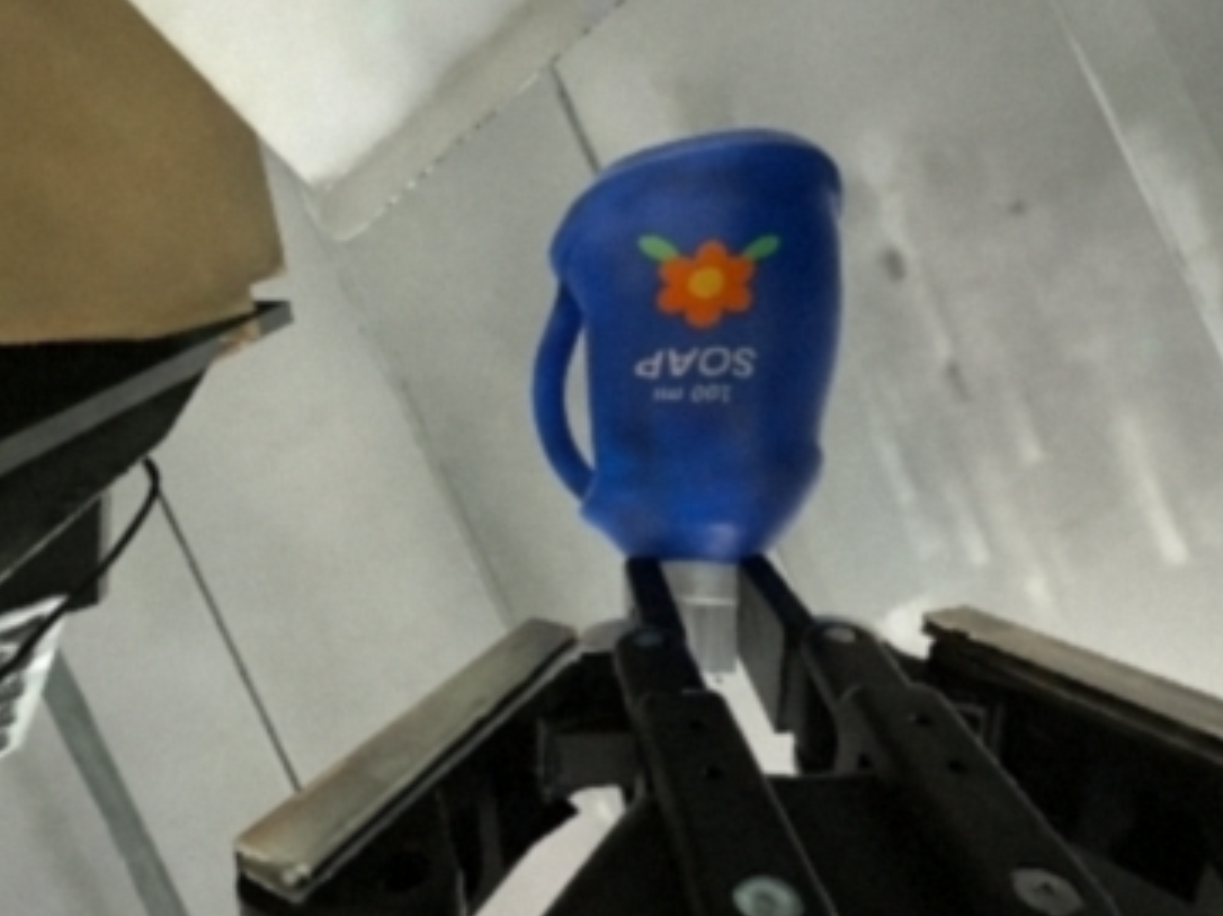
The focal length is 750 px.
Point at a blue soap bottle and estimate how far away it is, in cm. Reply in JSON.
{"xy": [687, 387], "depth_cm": 16.0}
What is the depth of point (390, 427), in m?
1.107
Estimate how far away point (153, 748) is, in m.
0.707
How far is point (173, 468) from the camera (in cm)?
82.5
